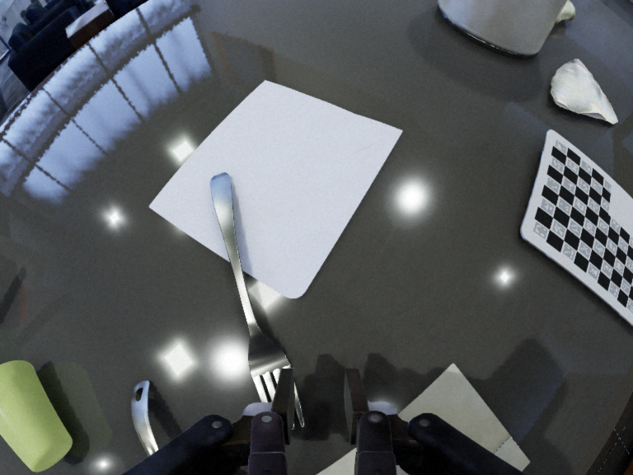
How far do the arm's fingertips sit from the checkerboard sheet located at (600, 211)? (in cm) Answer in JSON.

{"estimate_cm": 29.4}

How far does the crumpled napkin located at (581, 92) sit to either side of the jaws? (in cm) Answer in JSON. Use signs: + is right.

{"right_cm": 33.9}

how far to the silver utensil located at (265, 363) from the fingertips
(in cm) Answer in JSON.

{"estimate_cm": 5.3}

